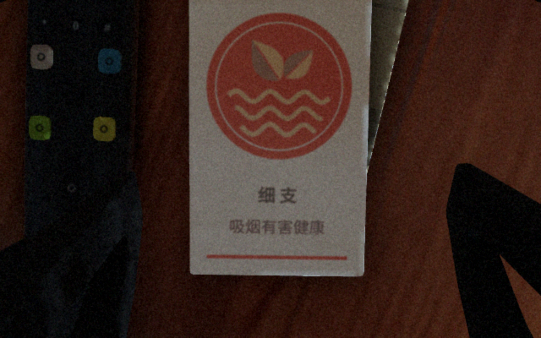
How far is the surface at [266, 6] from where the fingertips are?
about 7.2 centimetres
Guess how far the surface at [41, 206] is from the lens.
about 21.3 centimetres
How far must the jaws travel forward to reach the level of the surface at [258, 60]?
about 6.3 centimetres
Is my end effector aligned on the surface at [41, 206] inside 5 centimetres? True or false?
false
